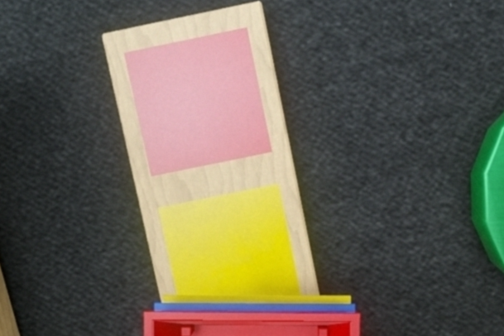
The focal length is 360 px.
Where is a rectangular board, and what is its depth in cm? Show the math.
Pixel: (223, 220)
Endpoints: (134, 180), (290, 147)
Size in pixels = √((290 - 134)² + (180 - 147)²) = 159 px
True size ≈ 7.0 cm
Depth = focal length × true size / size in pixels = 360 × 7.0 / 159 = 15.8 cm
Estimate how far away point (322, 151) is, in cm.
16.5
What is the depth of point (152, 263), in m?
0.17
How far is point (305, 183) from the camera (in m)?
0.17
